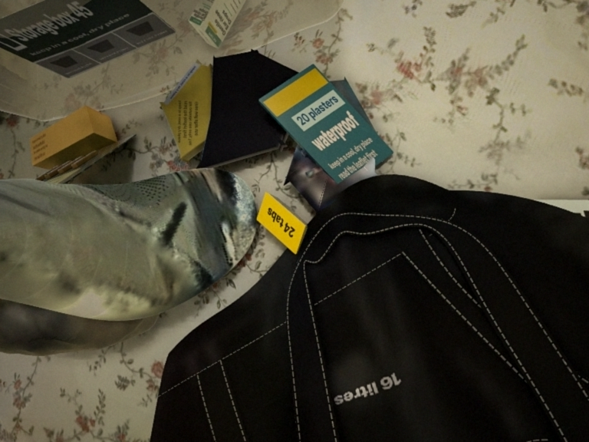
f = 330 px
depth of pixel <301, 322>: 12.5 inches
the grey bag seen at <105, 285>-the yellow package seen at <271, 218> closer to camera: the grey bag
pixel <259, 397> depth value: 12.2 inches
closer to viewer the yellow packet seen at <191, 94> vs pixel <558, 73>: pixel <558, 73>
straight-line distance the yellow packet seen at <191, 94> to the grey bag seen at <105, 285>: 10.5 inches
point-to-point distance pixel <414, 169>–the yellow package seen at <271, 218>: 7.0 inches
